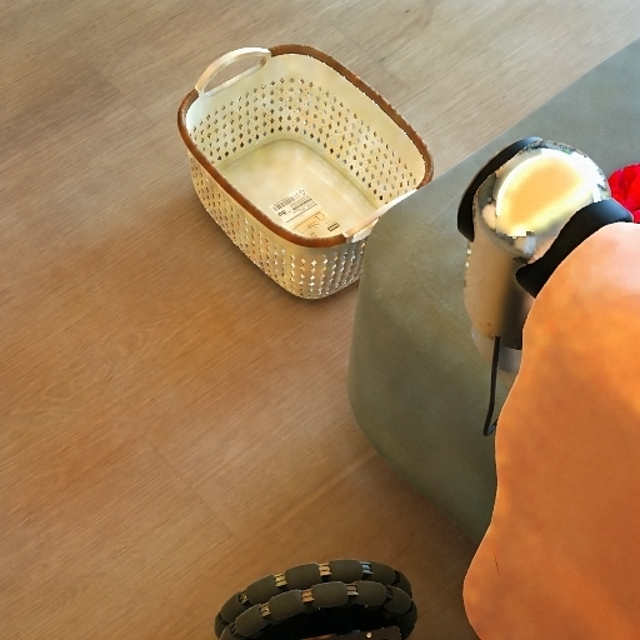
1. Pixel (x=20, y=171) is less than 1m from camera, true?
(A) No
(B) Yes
(A) No
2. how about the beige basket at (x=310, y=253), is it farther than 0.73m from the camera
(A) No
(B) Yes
(B) Yes
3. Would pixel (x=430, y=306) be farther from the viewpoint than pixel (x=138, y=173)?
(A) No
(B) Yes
(A) No
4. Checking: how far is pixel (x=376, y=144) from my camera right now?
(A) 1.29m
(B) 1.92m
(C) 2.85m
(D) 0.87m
(B) 1.92m
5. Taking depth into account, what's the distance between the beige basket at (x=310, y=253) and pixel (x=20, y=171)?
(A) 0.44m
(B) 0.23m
(A) 0.44m
